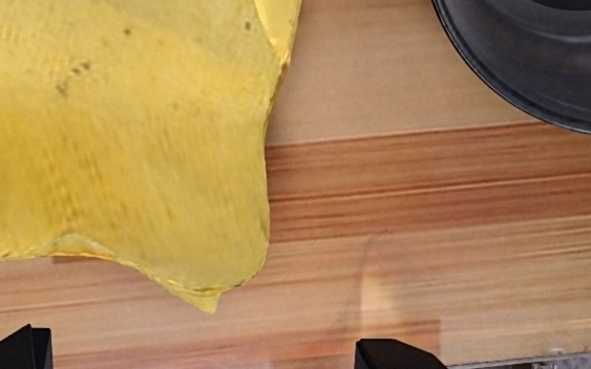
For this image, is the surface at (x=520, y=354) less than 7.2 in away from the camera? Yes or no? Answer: No.
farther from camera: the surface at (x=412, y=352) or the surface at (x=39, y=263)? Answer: The surface at (x=39, y=263).
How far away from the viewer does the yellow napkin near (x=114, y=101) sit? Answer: 12.3 in.
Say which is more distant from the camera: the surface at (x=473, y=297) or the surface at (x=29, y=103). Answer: The surface at (x=473, y=297).
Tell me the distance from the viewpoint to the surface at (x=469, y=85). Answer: 13.3 in.
